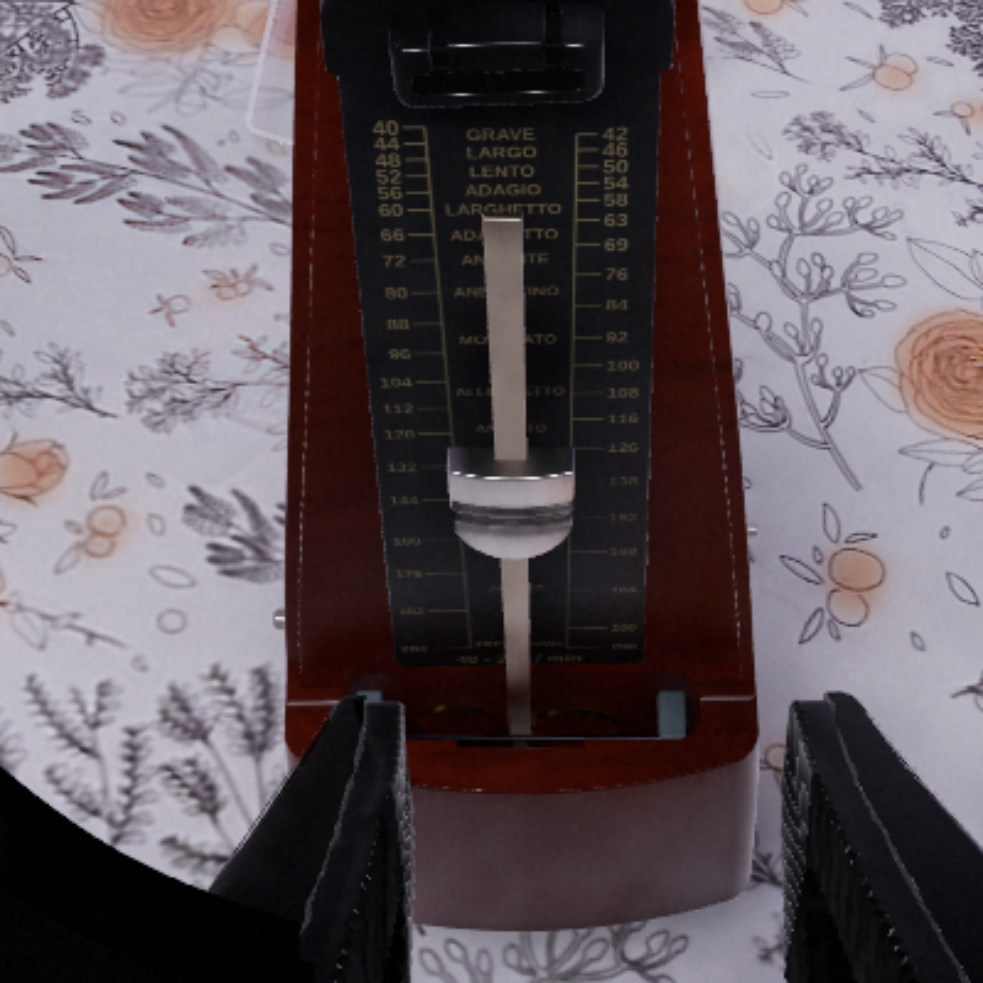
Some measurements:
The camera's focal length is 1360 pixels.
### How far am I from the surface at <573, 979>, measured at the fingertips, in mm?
175

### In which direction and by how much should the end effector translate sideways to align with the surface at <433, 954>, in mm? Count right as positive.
-28

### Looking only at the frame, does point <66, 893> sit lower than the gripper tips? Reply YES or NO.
YES.

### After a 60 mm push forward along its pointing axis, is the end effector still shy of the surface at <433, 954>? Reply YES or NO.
YES.

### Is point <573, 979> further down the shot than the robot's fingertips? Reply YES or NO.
YES.

